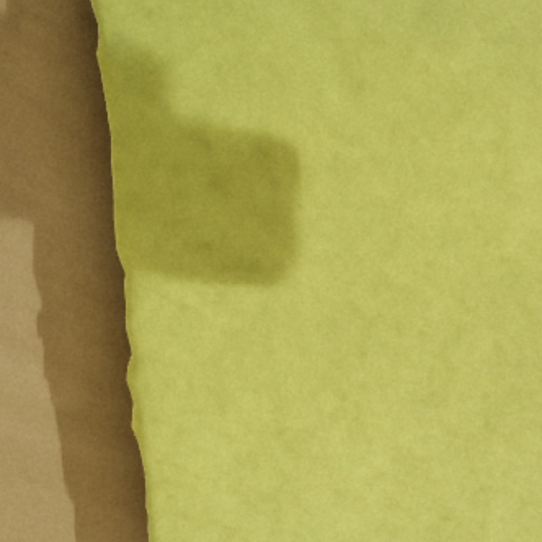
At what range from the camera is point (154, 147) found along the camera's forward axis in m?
0.16

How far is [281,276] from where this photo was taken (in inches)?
6.39

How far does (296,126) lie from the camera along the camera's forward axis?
154 millimetres

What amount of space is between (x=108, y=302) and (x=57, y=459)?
1.32 inches

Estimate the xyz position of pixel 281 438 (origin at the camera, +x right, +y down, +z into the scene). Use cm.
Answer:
(0.2, 2.6, 17.3)

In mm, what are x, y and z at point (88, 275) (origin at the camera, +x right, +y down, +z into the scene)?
(-30, 1, 187)

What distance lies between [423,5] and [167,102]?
3.7cm

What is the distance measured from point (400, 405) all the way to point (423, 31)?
0.185ft

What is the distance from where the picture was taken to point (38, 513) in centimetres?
20.6

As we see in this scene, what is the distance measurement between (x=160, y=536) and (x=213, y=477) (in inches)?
0.59

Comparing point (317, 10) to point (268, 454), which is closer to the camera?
point (317, 10)

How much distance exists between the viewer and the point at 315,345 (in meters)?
0.17

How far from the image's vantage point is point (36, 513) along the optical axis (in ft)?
0.68

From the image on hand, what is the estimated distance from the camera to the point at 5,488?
0.20 meters

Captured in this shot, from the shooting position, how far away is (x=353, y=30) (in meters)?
0.15

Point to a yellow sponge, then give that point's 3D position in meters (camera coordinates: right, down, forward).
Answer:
(262, 147), at (-0.001, -0.017, 0.156)
